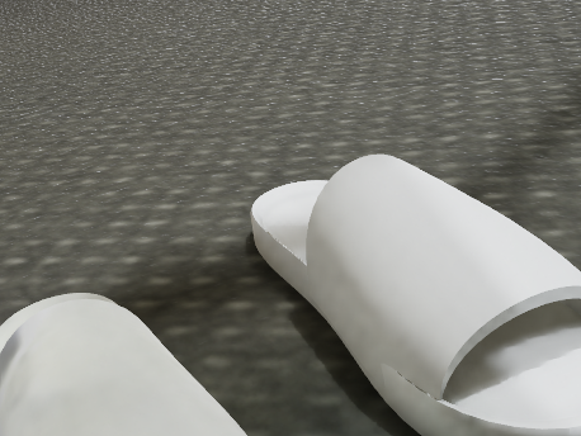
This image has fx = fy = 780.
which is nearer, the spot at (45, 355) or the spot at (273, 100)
Should be the spot at (45, 355).
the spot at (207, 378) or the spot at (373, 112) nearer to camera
It looks like the spot at (207, 378) is nearer.
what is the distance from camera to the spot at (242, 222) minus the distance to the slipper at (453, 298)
I'd say 0.208 metres.
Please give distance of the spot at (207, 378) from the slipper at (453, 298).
Estimated: 0.129 metres.
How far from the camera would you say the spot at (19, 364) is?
Roughly 0.285 metres from the viewpoint.
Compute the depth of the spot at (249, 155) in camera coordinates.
0.635 metres, roughly.
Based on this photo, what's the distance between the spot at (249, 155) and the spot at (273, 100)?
Looks like 0.134 metres.
